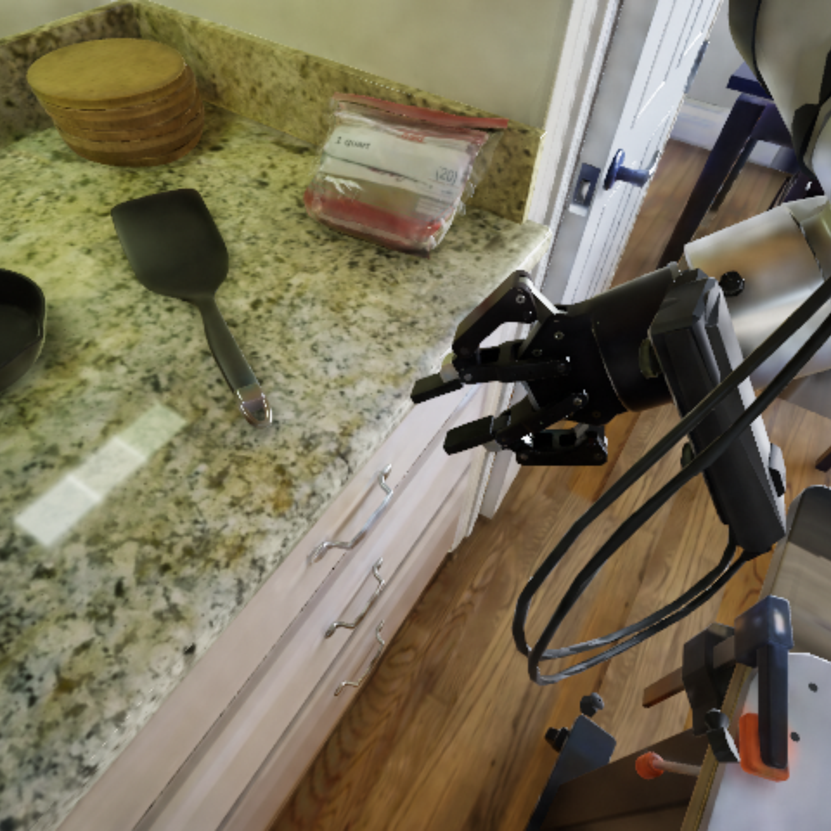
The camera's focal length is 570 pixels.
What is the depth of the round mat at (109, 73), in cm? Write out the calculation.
Physical size ≈ 18.0 cm
Edge pixels: (28, 73), (186, 73)
Size in pixels = 186 - 28 = 158 px
Distance from the camera = focal length · physical size / size in pixels = 570 · 18.0 / 158 = 64.9 cm
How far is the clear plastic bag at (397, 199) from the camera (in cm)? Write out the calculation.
Physical size ≈ 15.6 cm
Edge pixels: (387, 249), (416, 107)
Size in pixels = √((416 - 387)² + (249 - 107)²) = 145 px
Distance from the camera = focal length · physical size / size in pixels = 570 · 15.6 / 145 = 61.3 cm
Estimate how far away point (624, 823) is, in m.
0.657
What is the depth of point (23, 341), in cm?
50.4
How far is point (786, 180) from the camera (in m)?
1.537
